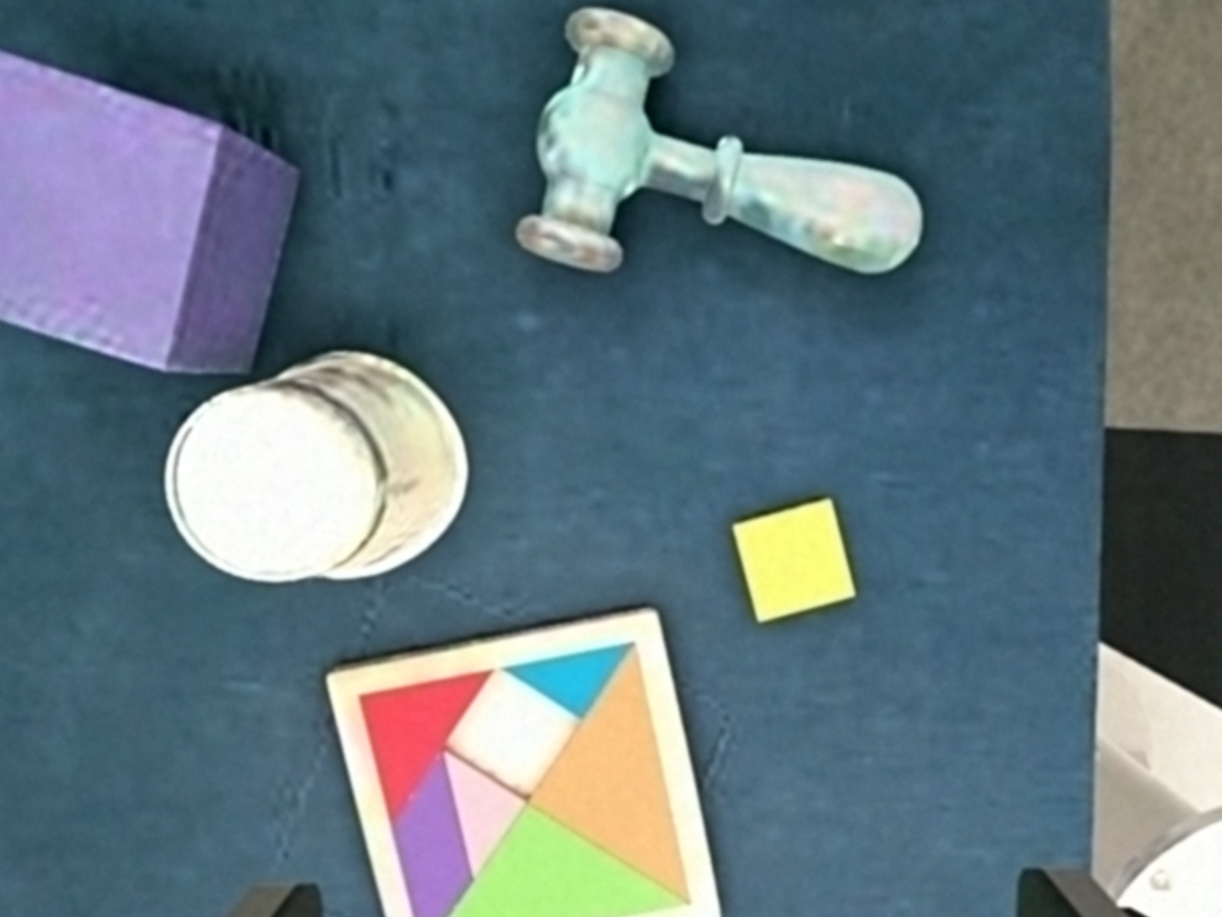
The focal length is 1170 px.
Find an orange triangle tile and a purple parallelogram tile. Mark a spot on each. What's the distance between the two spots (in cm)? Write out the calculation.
Orange triangle tile: at (618, 761), depth ≈ 42.1 cm
Purple parallelogram tile: at (422, 823), depth ≈ 42.3 cm
Offset across the image ≈ 7.5 cm
Depth offset = 42.3 − 42.1 = 0.2 cm
Straight-line distance = √(offset across the image² + depth offset²) = √(7.5² + 0.2²) = 7.5 cm
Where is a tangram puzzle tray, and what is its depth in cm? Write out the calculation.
Position in the image: (526, 736)
Opposite edges: (362, 827), (689, 762)
Apparent size = √((689 − 362)² + (827 − 762)²) = 333 px
Real size ≈ 12.1 cm
Distance = focal length × real size ÷ apparent size = 1170 × 12.1 ÷ 333 = 42.5 cm
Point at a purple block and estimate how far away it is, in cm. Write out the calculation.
Position in the image: (190, 200)
Opposite edges: (64, 338), (141, 97)
Apparent size = √((141 − 64)² + (338 − 97)²) = 253 px
Real size ≈ 7.1 cm
Distance = focal length × real size ÷ apparent size = 1170 × 7.1 ÷ 253 = 32.8 cm
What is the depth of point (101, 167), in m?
0.327
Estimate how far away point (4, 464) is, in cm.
40.7
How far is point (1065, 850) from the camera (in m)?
0.440
